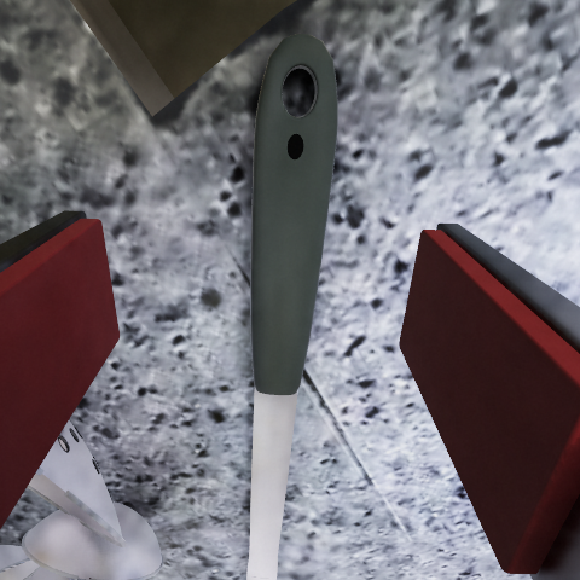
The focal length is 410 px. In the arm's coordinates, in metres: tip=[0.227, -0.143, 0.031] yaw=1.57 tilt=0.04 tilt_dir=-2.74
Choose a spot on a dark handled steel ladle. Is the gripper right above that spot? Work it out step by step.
Dark handled steel ladle: pixel (276, 353)
Going straight down, the gripper lands at: (271, 200)
Error right in the picture ≈ 0.003 m
Error up in the picture ≈ -0.059 m
Picture right, in the arm's axes = (cos(yaw), sin(yaw)) = (cos(1.57), sin(1.57)) = (0.001, 1.000)
Picture up, in the arm's axes = (-sin(yaw), cos(yaw)) = (-1.000, 0.001)
Move = error right × picture right + error up × picture up = 0.003 × (0.001, 1.000) + (-0.059) × (-1.000, 0.001) = (0.059, 0.003) m
Target = tip + move = (0.227, -0.143) + (0.059, 0.003) = (0.286, -0.140) m
Length of the move = √(0.059² + 0.003²) = 0.059 m
Lined up (within 0.02 m)? 0.059 ≥ 0.02, so no
